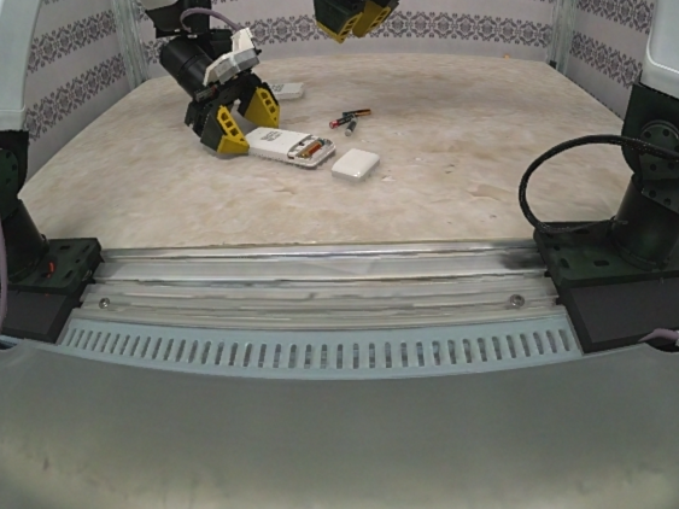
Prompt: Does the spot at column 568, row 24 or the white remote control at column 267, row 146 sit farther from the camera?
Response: the spot at column 568, row 24

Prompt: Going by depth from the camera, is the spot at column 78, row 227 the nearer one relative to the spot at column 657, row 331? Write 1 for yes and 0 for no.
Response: 0

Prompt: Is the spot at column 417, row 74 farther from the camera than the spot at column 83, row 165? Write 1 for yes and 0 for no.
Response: 1

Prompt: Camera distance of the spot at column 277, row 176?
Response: 0.416m

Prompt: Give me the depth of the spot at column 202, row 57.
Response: 0.432m

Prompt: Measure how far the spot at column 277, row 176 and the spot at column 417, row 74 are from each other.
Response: 0.441m

